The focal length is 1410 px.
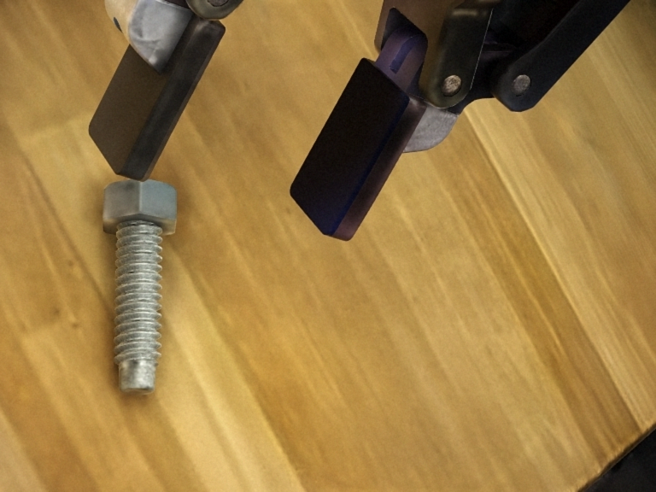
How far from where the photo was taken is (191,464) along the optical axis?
344 millimetres

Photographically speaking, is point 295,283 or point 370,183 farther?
point 295,283

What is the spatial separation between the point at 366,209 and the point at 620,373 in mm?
170

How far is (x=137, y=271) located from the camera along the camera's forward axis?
1.119ft

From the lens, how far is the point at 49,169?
1.148 ft

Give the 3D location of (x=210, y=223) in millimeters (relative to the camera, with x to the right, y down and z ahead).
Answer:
(-31, -6, 376)

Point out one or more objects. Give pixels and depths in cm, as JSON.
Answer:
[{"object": "grey bolt", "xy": [135, 203], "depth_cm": 34.1}]

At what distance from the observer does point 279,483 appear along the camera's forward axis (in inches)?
14.12

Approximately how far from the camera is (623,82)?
525 mm

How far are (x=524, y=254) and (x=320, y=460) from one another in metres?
0.118

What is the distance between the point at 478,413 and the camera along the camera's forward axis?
1.353 feet

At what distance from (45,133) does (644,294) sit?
0.226 m

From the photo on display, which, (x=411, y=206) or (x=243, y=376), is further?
(x=411, y=206)

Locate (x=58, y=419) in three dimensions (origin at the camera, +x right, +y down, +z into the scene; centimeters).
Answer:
(-6.2, 4.0, 32.6)

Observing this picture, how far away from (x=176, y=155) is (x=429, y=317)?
91 mm

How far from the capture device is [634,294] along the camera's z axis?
481 mm

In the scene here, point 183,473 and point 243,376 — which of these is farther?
point 243,376

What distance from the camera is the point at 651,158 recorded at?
51.7 cm
